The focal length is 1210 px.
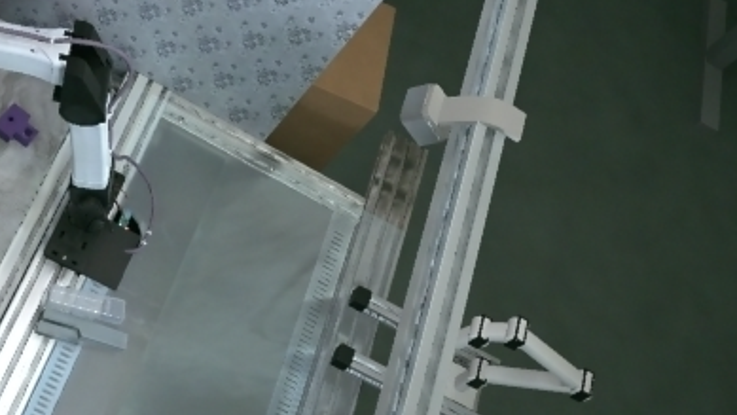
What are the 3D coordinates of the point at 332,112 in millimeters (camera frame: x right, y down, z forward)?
(-72, -189, 2406)

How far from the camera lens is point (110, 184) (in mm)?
1852

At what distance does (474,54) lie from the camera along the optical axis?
120.1cm

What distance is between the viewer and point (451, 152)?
1120 millimetres

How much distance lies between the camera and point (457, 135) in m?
1.13

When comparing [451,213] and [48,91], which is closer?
[451,213]

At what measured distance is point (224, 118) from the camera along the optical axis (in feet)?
7.18

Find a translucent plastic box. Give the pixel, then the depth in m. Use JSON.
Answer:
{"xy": [110, 311], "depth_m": 1.893}

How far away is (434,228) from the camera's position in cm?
106.9

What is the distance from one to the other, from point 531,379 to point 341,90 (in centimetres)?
67.5

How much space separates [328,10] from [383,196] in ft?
1.60

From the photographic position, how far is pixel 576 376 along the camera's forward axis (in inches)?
80.40

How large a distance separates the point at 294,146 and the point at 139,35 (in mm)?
546

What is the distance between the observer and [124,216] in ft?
6.57

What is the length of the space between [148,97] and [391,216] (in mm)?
504

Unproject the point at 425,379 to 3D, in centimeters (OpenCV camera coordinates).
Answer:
(4.2, 13.0, 93.4)
